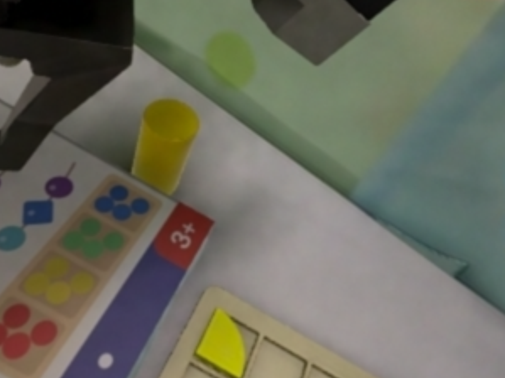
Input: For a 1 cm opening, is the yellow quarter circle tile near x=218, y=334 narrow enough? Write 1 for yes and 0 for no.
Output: 0
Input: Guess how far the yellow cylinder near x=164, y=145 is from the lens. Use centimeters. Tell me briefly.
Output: I'd estimate 20.2 cm.
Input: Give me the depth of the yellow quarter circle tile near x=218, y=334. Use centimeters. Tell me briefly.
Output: About 19.7 cm.
